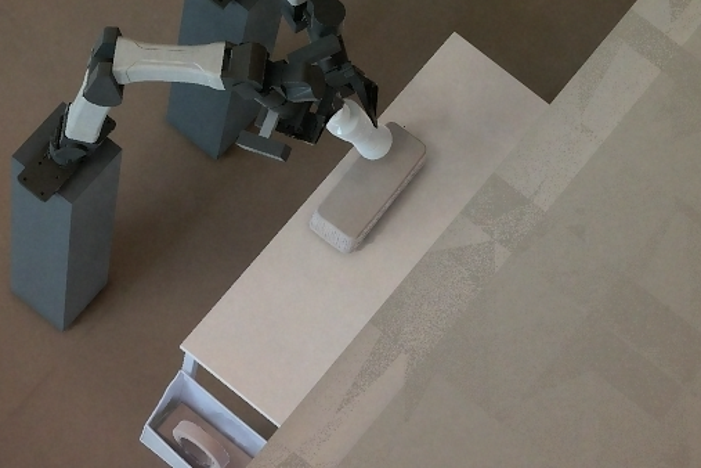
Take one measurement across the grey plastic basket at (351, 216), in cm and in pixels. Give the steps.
Actual span ≈ 24.7 cm
Opposite edges: (325, 240), (411, 134)
Span in pixels = √((411 − 325)² + (240 − 134)²) = 136 px
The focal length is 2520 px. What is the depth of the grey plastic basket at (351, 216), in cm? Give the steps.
Depth = focal length × actual span ÷ span in pixels = 2520 × 24.7 ÷ 136 = 457.7 cm
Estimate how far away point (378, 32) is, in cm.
549.1
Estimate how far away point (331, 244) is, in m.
4.489
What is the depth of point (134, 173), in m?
5.303
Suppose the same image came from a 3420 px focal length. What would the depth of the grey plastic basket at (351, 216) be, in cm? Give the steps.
Depth = focal length × actual span ÷ span in pixels = 3420 × 24.7 ÷ 136 = 621.1 cm
